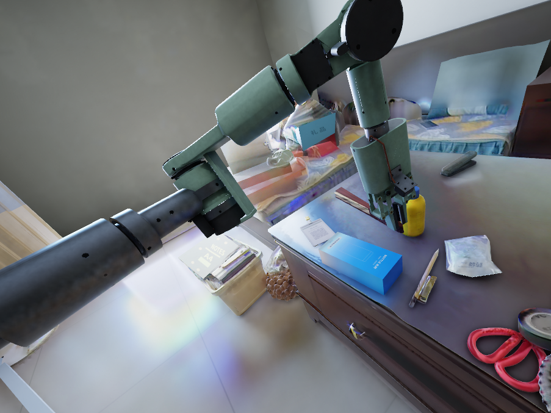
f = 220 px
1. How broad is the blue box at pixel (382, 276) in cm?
roughly 9.1 centimetres
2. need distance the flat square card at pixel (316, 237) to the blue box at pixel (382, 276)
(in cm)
roughly 27.0 centimetres
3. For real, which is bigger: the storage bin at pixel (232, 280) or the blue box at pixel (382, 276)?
the storage bin
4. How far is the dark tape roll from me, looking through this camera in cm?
roughly 32.7 centimetres
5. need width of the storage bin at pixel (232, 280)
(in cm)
roughly 29.4 centimetres
